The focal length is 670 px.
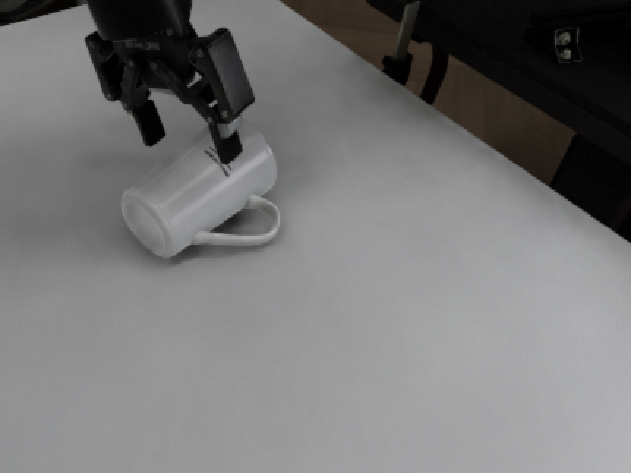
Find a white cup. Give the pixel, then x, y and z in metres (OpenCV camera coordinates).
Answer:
(182, 186), at (-0.112, -0.042, 0.559)

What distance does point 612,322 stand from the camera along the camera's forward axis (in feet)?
1.955

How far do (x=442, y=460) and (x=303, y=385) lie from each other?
11.1cm

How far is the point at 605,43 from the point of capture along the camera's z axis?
30.87 inches

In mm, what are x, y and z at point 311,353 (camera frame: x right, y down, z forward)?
(-4, 93, 536)

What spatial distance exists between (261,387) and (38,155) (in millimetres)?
361

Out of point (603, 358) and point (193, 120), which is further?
point (193, 120)

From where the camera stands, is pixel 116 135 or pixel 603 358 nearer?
pixel 603 358

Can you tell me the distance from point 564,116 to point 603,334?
24.7cm

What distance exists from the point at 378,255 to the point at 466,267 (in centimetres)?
7.7

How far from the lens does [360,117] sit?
30.64 inches

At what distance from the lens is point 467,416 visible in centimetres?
51.2

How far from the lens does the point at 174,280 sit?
57.5cm

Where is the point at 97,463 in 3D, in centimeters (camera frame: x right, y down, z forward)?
(-15.2, 15.9, 44.6)

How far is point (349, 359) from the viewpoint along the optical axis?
1.760 feet

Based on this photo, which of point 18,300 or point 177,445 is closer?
point 177,445

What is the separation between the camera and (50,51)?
824 millimetres

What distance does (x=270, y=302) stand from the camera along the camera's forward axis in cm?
57.0
